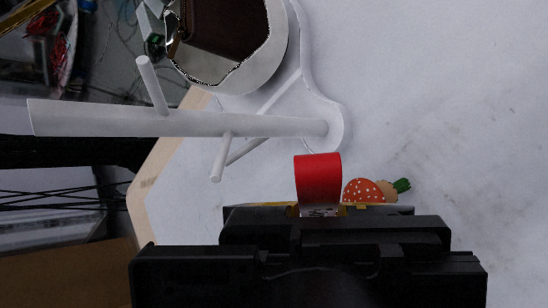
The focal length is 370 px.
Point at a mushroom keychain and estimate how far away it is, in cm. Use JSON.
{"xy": [312, 202], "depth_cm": 14.3}
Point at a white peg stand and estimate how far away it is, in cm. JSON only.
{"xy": [324, 124], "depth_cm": 36.9}
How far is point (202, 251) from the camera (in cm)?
10.0
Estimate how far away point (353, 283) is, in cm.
9.5
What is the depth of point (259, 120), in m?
0.30
